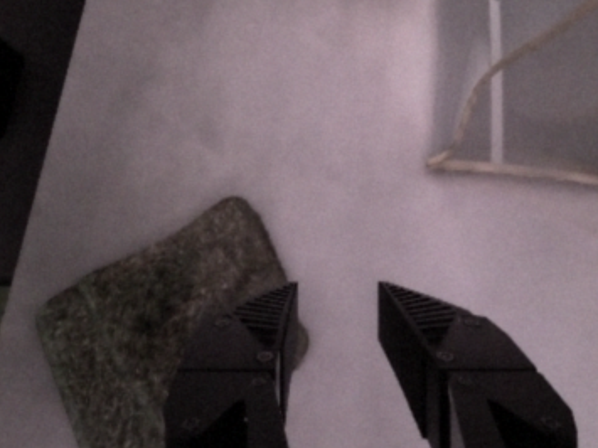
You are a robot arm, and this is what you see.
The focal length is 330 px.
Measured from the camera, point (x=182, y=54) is 25.8 centimeters away.
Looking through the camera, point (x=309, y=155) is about 26.2 centimeters away.
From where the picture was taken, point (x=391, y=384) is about 25.3 centimeters away.
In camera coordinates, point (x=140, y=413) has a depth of 23.0 centimeters.
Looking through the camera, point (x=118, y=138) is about 24.7 centimeters away.
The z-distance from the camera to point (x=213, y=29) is 26.2 centimeters.
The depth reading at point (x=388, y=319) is 13.6 centimeters.
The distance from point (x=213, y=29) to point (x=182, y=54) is 3.4 centimeters.
